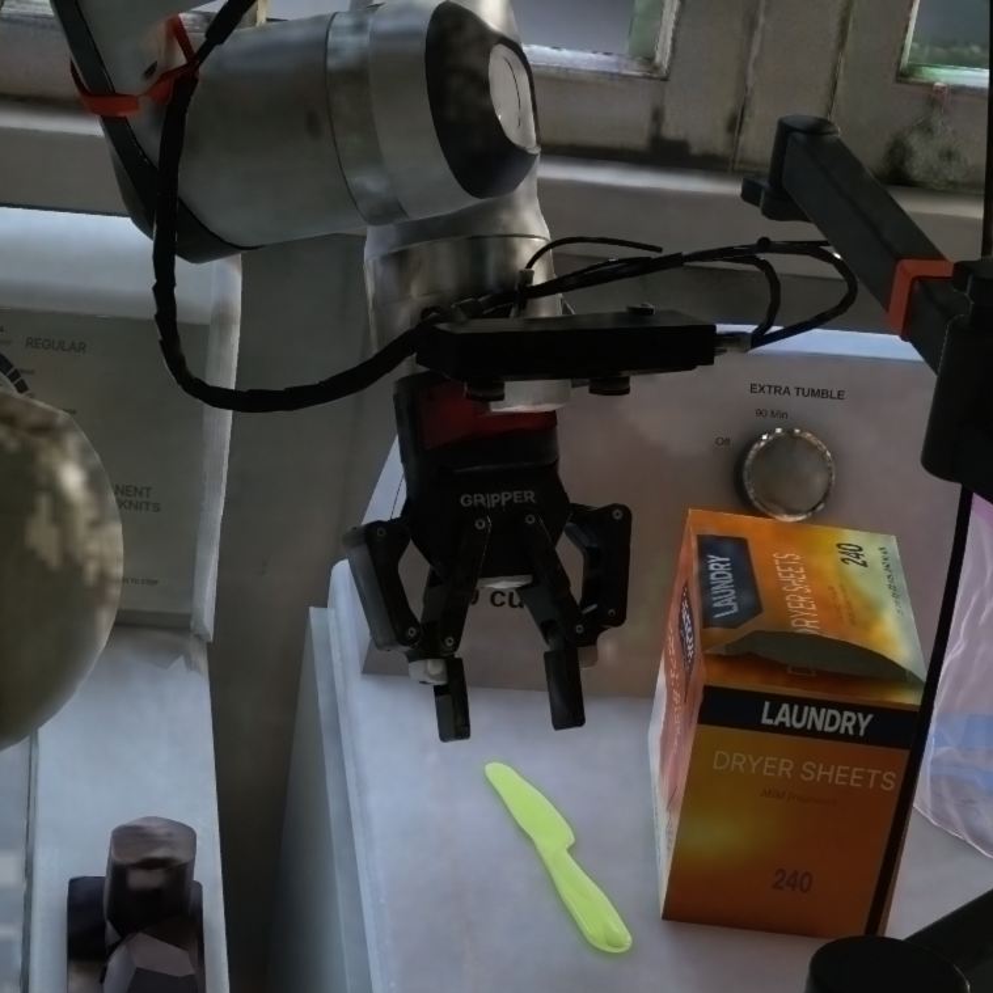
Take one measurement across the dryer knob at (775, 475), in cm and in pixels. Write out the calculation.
Physical size ~ 5.1 cm
Edges: (733, 475), (834, 475)
Apparent size = 834 - 733 = 101 px
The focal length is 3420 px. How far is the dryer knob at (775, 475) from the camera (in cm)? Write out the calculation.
Depth = focal length * physical size / apparent size = 3420 * 5.1 / 101 = 172.7 cm
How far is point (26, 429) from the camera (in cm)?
92.0
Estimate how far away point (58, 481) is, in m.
0.916
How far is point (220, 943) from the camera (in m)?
1.497
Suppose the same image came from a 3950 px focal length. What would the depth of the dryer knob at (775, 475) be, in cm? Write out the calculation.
Depth = focal length * physical size / apparent size = 3950 * 5.1 / 101 = 199.5 cm
